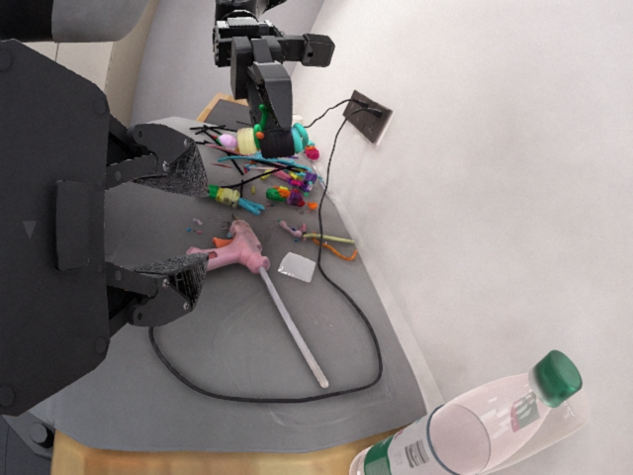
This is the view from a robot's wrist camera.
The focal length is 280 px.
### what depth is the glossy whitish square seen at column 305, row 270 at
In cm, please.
Estimated at 41.7 cm.

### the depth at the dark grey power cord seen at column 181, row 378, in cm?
Around 21.9 cm.

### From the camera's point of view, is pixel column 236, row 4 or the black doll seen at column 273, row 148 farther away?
Pixel column 236, row 4, I'd say.

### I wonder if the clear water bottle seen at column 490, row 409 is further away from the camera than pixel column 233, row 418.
no

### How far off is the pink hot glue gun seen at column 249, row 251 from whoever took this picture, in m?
0.374 m, roughly.

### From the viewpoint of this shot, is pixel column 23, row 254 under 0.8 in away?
no

